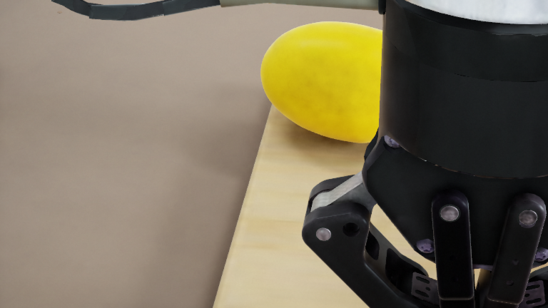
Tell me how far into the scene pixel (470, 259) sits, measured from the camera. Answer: 36.1 cm
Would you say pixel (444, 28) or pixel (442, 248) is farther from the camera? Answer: Pixel (442, 248)
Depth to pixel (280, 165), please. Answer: 55.9 cm
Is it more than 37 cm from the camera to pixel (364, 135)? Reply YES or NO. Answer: YES
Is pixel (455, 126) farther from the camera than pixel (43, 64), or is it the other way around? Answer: Pixel (43, 64)
